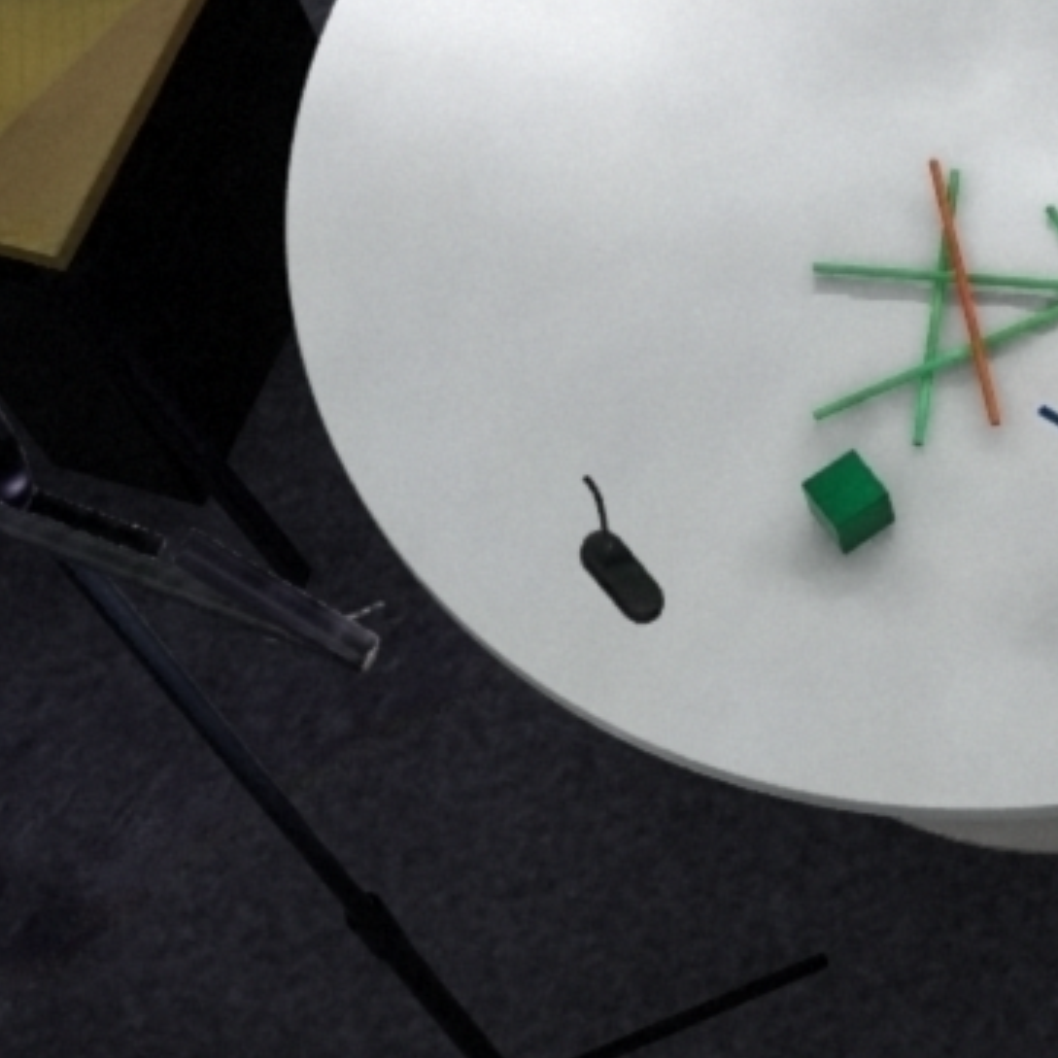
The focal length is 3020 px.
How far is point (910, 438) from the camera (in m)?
2.35
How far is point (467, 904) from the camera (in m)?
2.99
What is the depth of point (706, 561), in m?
2.32
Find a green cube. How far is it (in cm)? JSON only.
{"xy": [855, 517], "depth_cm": 227.4}
